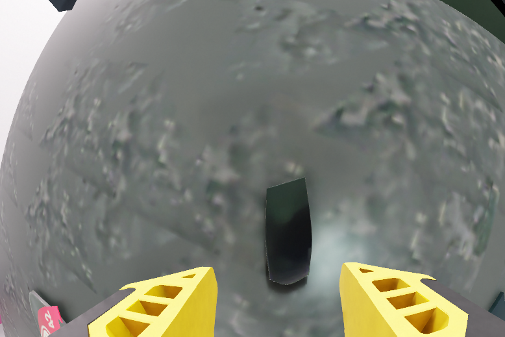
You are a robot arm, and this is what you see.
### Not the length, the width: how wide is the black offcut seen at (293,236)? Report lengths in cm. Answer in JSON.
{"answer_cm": 2.6}

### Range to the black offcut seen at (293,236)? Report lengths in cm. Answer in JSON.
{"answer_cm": 12.9}

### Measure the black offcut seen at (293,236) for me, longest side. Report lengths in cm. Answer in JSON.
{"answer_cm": 6.0}

